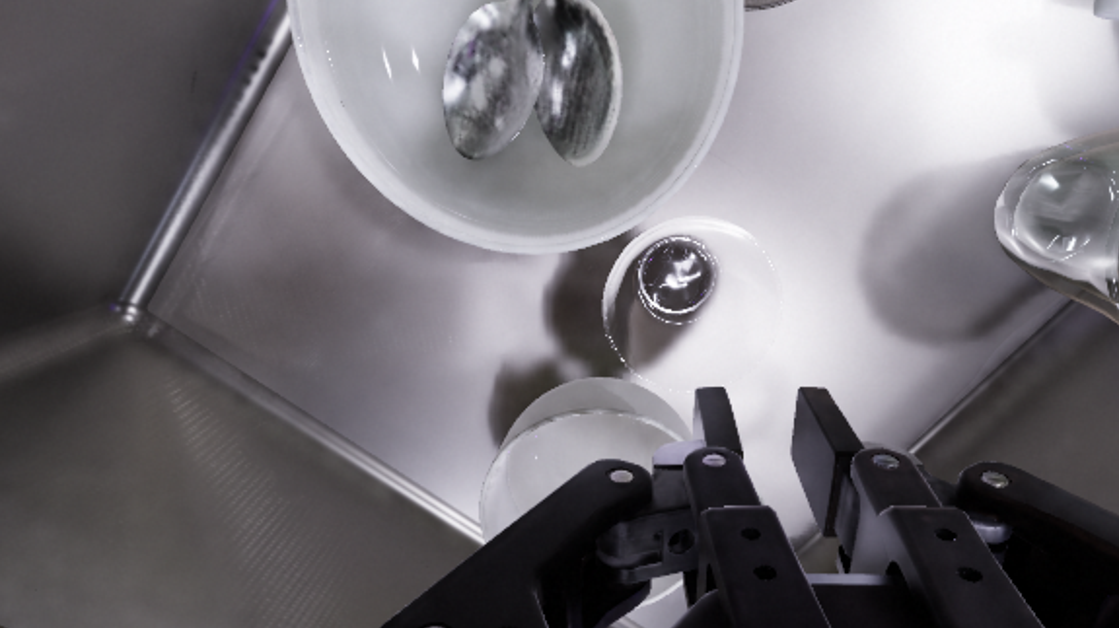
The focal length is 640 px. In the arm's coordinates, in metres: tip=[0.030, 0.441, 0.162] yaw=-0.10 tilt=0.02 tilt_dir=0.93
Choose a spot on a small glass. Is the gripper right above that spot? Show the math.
Small glass: pixel (682, 279)
Where the gripper would land: (697, 281)
Gap right in the image ≈ -0.008 m
Gap up in the image ≈ 0.001 m
Image right, in the arm's axes = (cos(yaw), sin(yaw)) = (cos(-0.10), sin(-0.10)) = (0.995, -0.100)
Image up, in the arm's axes = (-sin(yaw), cos(yaw)) = (0.100, 0.995)
Move = gap right × image right + gap up × image up = -0.008 × (0.995, -0.100) + 0.001 × (0.100, 0.995) = (-0.008, 0.002) m
Goal = tip + move = (0.030, 0.441) + (-0.008, 0.002) = (0.022, 0.443) m
Distance to move = √((-0.008)² + 0.002²) = 0.008 m
Lined up (within 0.02 m)? 0.008 < 0.02, so yes
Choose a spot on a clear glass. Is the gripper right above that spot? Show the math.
Clear glass: pixel (1108, 234)
Where the gripper would land: (697, 281)
Gap right in the image ≈ 0.129 m
Gap up in the image ≈ 0.039 m
Image right, in the arm's axes = (cos(yaw), sin(yaw)) = (cos(-0.10), sin(-0.10)) = (0.995, -0.100)
Image up, in the arm's axes = (-sin(yaw), cos(yaw)) = (0.100, 0.995)
Move = gap right × image right + gap up × image up = 0.129 × (0.995, -0.100) + 0.039 × (0.100, 0.995) = (0.132, 0.026) m
Goal = tip + move = (0.030, 0.441) + (0.132, 0.026) = (0.162, 0.467) m
Distance to move = √(0.132² + 0.026²) = 0.135 m
Lined up (within 0.02 m)? 0.135 ≥ 0.02, so no
